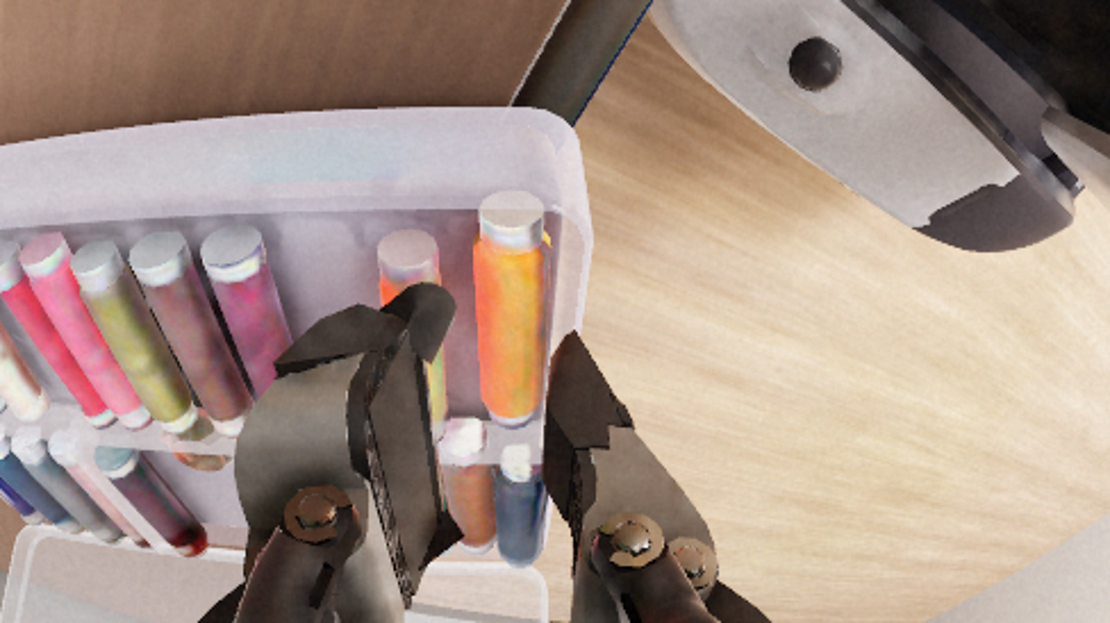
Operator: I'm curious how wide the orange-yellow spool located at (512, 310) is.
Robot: 0.6 inches
